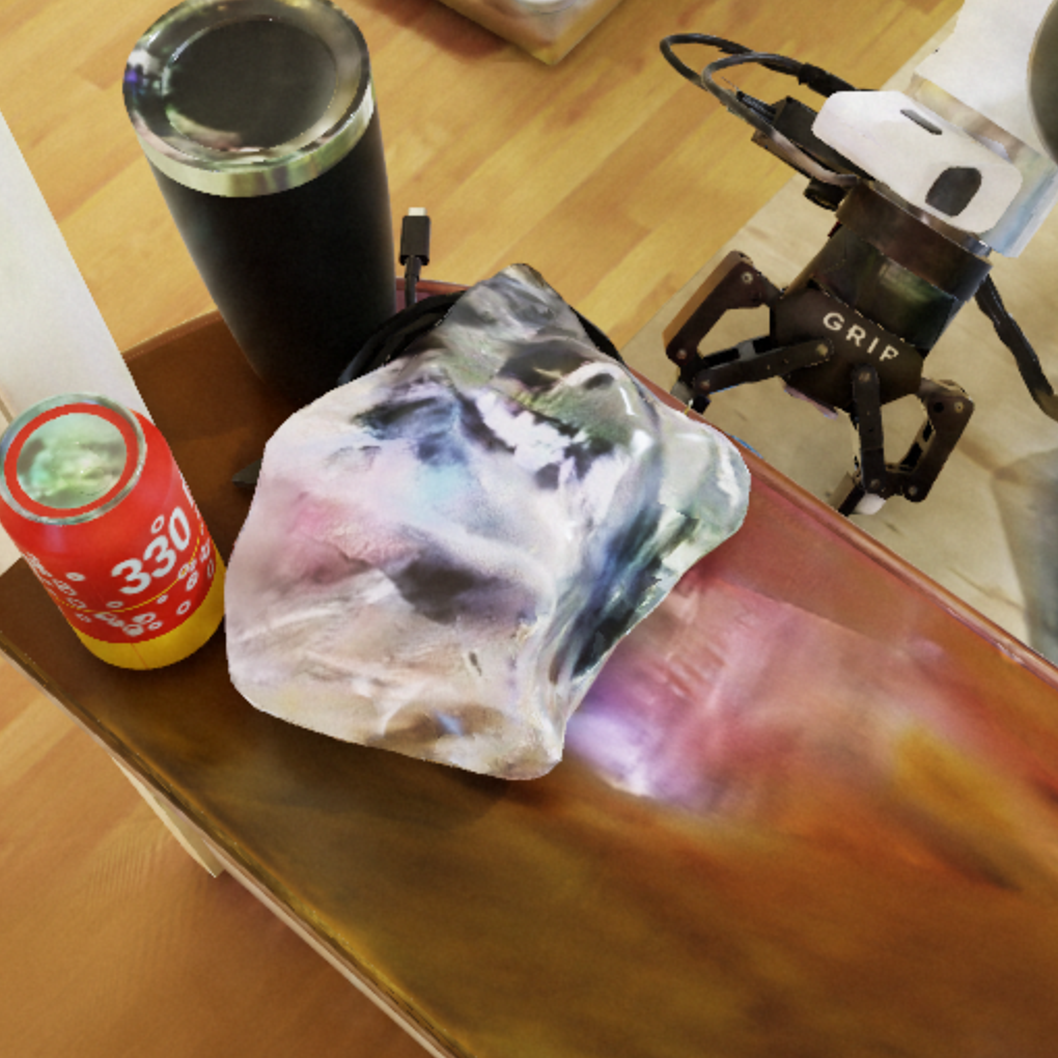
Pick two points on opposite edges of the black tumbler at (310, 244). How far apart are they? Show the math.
True size ≈ 7.7 cm
Opposite edges: (199, 272), (391, 224)
Apparent size = sqrt((391 - 199)^2 + (272 - 224)^2) = 198 px
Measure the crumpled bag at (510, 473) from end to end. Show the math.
True size ≈ 19.4 cm
Opposite edges: (349, 742), (598, 327)
Apparent size = sqrt((598 - 349)^2 + (742 - 327)^2) = 484 px
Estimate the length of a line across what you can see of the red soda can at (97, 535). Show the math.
True size ≈ 6.2 cm
Opposite edges: (31, 569), (188, 490)
Apparent size = sqrt((188 - 31)^2 + (569 - 490)^2) = 176 px
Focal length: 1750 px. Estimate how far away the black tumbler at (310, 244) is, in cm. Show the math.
Distance = focal length * true size / apparent size = 1750 * 7.7 / 198 = 68.1 cm
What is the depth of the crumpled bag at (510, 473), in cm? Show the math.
Distance = focal length * true size / apparent size = 1750 * 19.4 / 484 = 70.1 cm
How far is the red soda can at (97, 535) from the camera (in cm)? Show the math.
Distance = focal length * true size / apparent size = 1750 * 6.2 / 176 = 61.6 cm
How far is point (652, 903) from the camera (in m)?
0.661
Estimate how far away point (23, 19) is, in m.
2.271
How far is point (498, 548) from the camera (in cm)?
64.7
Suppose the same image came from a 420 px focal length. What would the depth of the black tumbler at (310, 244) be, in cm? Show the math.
Distance = focal length * true size / apparent size = 420 * 7.7 / 198 = 16.3 cm
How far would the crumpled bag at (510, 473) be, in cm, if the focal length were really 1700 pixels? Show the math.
Distance = focal length * true size / apparent size = 1700 * 19.4 / 484 = 68.1 cm
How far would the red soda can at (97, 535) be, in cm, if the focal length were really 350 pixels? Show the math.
Distance = focal length * true size / apparent size = 350 * 6.2 / 176 = 12.3 cm
